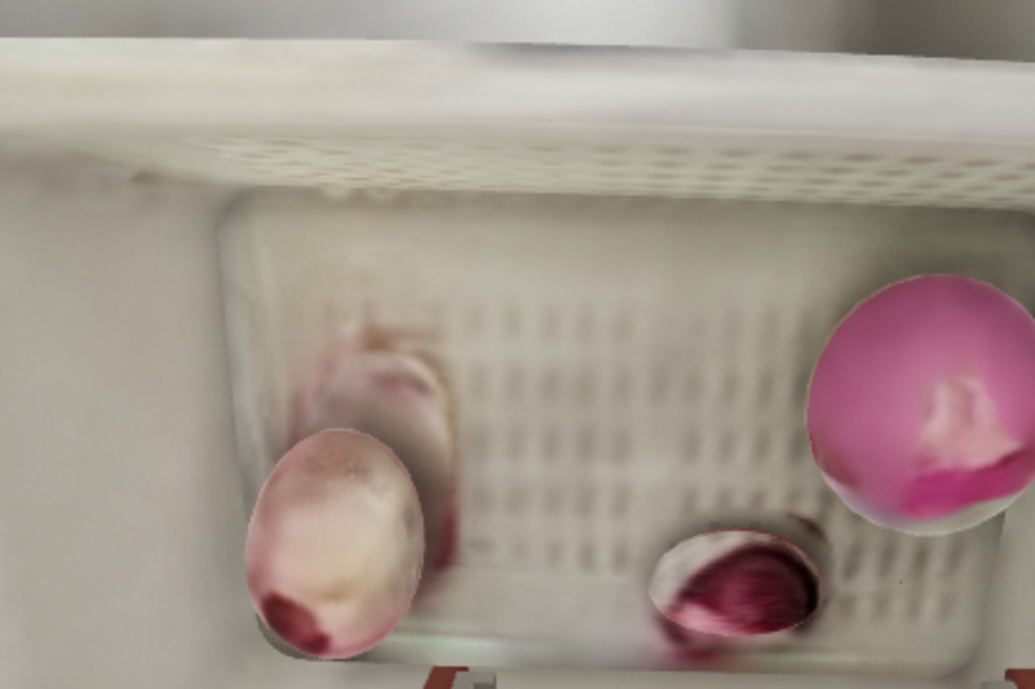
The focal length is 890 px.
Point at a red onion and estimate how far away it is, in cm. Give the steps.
Location: (895, 424)
Edge pixels: (840, 498), (1027, 311)
Apparent size = sqrt((1027 - 840)^2 + (498 - 311)^2) = 264 px
Physical size: about 4.8 cm
Depth = focal length * physical size / apparent size = 890 * 4.8 / 264 = 16.2 cm
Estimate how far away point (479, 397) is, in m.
0.197
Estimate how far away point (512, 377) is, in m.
0.196
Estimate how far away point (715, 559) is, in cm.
20.3
